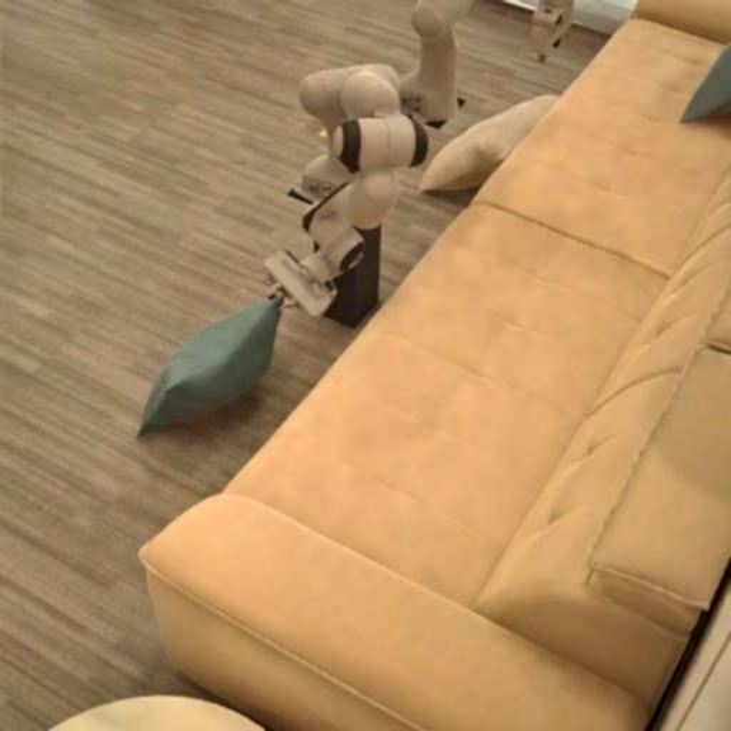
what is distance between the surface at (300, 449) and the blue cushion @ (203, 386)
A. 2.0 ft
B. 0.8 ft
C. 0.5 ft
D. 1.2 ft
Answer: D
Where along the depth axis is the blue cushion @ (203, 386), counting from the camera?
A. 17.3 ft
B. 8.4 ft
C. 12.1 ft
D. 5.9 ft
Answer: B
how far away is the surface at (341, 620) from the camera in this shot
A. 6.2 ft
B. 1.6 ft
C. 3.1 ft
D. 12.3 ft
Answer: A
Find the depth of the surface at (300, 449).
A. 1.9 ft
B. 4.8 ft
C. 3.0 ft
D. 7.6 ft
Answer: D
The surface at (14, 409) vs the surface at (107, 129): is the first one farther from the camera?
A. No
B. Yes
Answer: A
